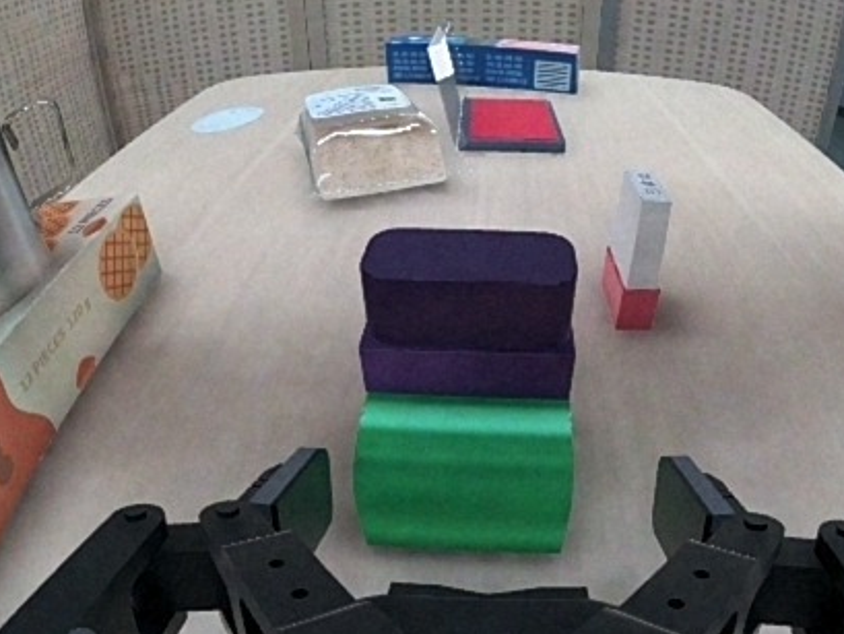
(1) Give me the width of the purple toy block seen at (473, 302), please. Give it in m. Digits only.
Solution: 0.057
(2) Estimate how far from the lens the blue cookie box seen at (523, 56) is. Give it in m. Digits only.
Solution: 0.550
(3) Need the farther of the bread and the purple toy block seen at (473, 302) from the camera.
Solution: bread
